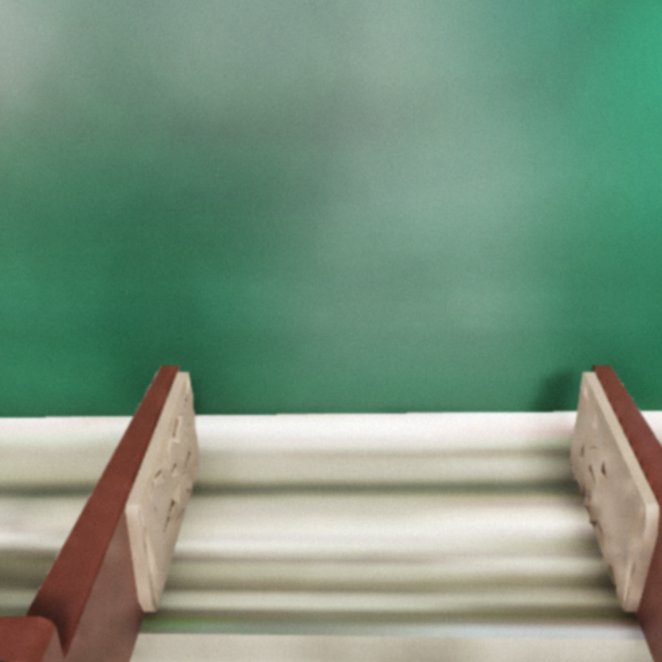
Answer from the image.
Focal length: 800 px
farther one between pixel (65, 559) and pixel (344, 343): pixel (344, 343)
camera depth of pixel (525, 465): 16.4 cm
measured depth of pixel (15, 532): 15.2 cm
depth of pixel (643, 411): 17.3 cm
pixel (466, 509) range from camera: 15.0 cm
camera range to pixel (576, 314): 16.2 cm
